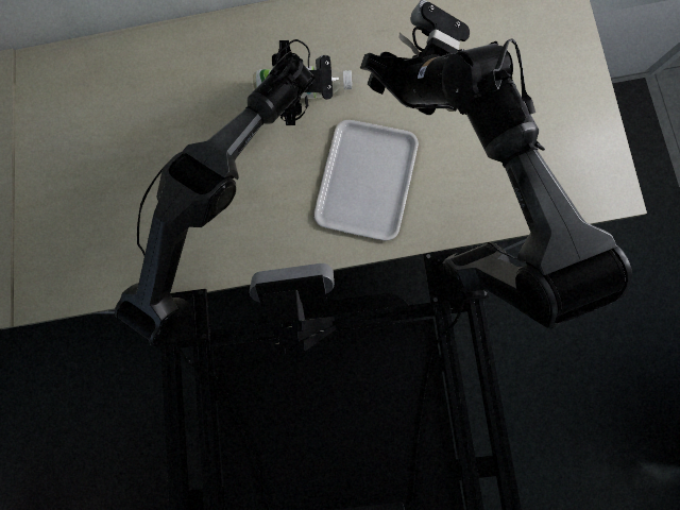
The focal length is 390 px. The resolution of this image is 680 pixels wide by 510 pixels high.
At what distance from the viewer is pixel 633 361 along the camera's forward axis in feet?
4.98

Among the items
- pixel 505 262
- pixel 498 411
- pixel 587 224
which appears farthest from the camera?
pixel 498 411

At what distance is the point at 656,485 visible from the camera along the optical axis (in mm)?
1453

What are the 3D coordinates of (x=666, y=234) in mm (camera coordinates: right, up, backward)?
(1319, 84, -1583)

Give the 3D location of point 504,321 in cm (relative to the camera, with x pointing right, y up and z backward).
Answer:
(65.5, -26.5, -156.5)

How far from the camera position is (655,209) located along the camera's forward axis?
1600mm

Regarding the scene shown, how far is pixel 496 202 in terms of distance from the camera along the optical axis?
0.88 m

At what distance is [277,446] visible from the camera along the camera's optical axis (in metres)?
0.84

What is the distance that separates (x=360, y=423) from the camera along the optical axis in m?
0.83

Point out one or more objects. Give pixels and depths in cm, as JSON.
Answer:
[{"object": "white tray", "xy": [378, 166], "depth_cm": 90.5}]

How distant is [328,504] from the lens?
32.07 inches

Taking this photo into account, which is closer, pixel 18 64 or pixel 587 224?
pixel 587 224

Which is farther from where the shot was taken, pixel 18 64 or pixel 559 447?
pixel 559 447

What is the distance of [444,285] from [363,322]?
0.635 ft

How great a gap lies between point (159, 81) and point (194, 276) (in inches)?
19.61

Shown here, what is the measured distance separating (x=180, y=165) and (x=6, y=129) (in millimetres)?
705

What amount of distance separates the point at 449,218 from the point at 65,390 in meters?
1.69

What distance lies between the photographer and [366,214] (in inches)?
35.05
